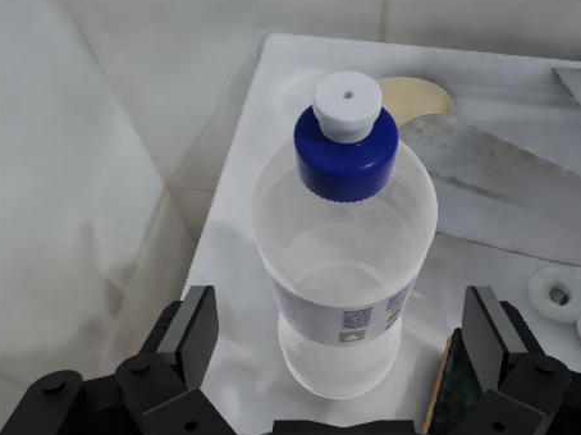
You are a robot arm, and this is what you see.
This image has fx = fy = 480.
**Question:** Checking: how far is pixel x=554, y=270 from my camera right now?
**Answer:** About 367 mm.

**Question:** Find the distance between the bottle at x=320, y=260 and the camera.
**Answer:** Its depth is about 128 mm.

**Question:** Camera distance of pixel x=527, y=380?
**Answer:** I'd estimate 110 mm.

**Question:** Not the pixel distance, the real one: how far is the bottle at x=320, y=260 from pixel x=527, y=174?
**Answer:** The distance is about 171 mm.

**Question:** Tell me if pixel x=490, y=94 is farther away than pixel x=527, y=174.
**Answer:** Yes

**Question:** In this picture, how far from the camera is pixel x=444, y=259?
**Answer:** 370 mm.

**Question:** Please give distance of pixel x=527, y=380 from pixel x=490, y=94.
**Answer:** They're about 307 mm apart.

